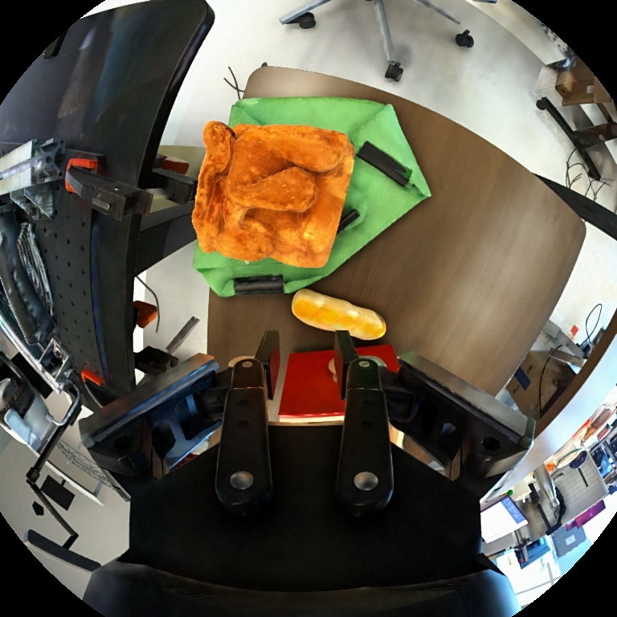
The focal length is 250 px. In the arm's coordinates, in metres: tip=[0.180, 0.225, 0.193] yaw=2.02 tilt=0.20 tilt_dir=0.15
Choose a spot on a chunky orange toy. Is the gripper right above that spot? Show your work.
Chunky orange toy: pixel (278, 219)
Going straight down, the gripper lands at: (314, 274)
Offset right in the image ≈ -0.026 m
Offset up in the image ≈ 0.059 m
Image right, in the arm's axes = (cos(yaw), sin(yaw)) = (cos(2.02), sin(2.02)) = (-0.434, 0.901)
Image up, in the arm's axes = (-sin(yaw), cos(yaw)) = (-0.901, -0.434)
Move = offset right × image right + offset up × image up = -0.026 × (-0.434, 0.901) + 0.059 × (-0.901, -0.434) = (-0.042, -0.049) m
Goal = tip + move = (0.180, 0.225) + (-0.042, -0.049) = (0.138, 0.176) m
Length of the move = √((-0.042)² + (-0.049)²) = 0.065 m
Lined up (within 0.02 m)? 0.065 ≥ 0.02, so no
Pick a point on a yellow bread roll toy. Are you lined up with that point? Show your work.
Yellow bread roll toy: pixel (315, 313)
Going straight down, the gripper lands at: (314, 274)
Offset right in the image ≈ 0.001 m
Offset up in the image ≈ -0.034 m
Image right, in the arm's axes = (cos(yaw), sin(yaw)) = (cos(2.02), sin(2.02)) = (-0.434, 0.901)
Image up, in the arm's axes = (-sin(yaw), cos(yaw)) = (-0.901, -0.434)
Move = offset right × image right + offset up × image up = 0.001 × (-0.434, 0.901) + (-0.034) × (-0.901, -0.434) = (0.030, 0.016) m
Goal = tip + move = (0.180, 0.225) + (0.030, 0.016) = (0.210, 0.241) m
Length of the move = √(0.030² + 0.016²) = 0.034 m
Lined up (within 0.02 m)? 0.034 ≥ 0.02, so no
